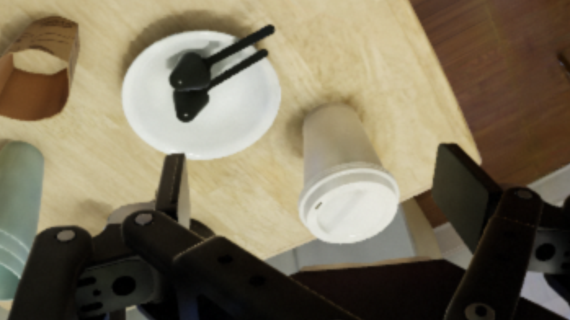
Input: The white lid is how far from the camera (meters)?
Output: 0.40 m
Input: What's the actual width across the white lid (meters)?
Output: 0.09 m
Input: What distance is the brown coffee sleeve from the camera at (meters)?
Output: 0.37 m
